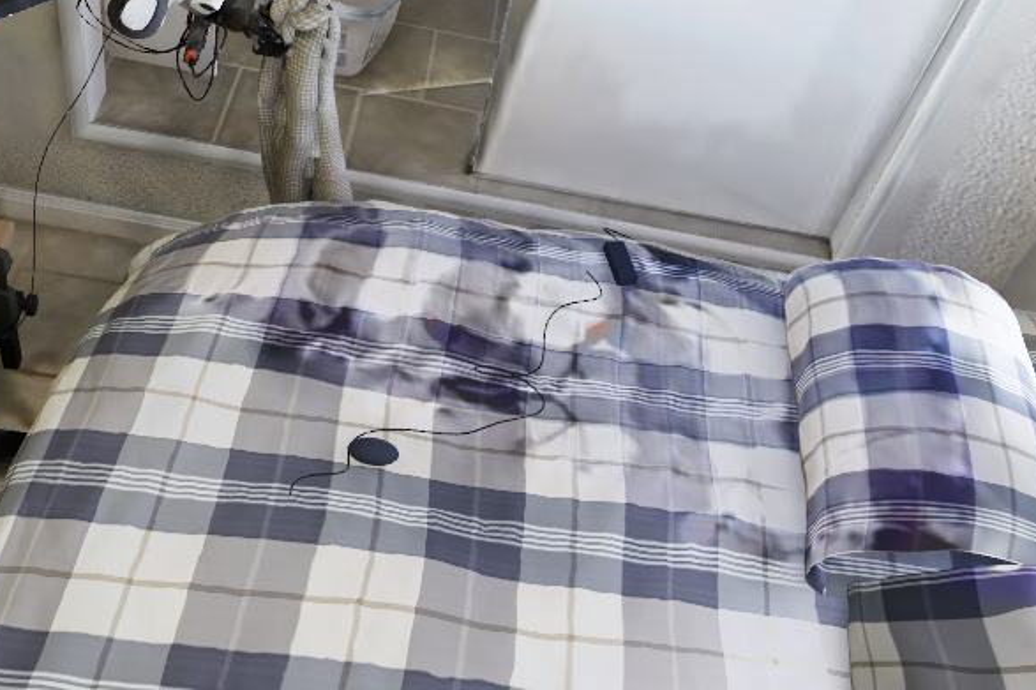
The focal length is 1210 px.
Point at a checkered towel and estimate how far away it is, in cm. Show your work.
Location: (306, 80)
Endpoints: (257, 96), (333, 91)
Size in pixels = √((333 - 257)² + (96 - 91)²) = 76 px
Real size ≈ 14.0 cm
Depth = focal length × real size / size in pixels = 1210 × 14.0 / 76 = 222.9 cm
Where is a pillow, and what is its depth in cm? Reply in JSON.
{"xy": [879, 399], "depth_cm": 198.9}
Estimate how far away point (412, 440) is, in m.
1.980
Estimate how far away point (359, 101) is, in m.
3.024
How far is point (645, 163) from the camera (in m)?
2.866
